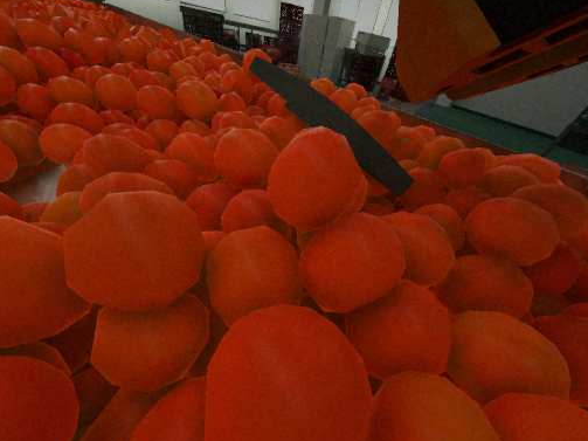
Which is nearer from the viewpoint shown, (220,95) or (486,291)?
(486,291)

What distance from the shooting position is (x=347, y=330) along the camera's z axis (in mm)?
65

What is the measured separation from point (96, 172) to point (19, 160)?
108 mm

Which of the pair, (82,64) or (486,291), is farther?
(82,64)

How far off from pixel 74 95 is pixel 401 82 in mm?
247

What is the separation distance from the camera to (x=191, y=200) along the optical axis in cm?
10.1

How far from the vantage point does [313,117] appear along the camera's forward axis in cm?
12.7

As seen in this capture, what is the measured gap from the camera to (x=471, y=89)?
93 mm

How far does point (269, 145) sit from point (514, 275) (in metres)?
0.108

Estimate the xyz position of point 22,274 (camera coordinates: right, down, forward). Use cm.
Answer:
(-5.9, 1.2, 4.8)

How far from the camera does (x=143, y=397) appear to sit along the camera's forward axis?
0.051 m

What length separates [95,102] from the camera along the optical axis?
20.1 cm

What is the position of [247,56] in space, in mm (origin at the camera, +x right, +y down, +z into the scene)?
(-43, -153, 217)

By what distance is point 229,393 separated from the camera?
0.029 metres

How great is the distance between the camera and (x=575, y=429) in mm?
38

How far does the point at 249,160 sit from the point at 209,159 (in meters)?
0.039

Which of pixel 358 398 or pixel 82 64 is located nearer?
pixel 358 398
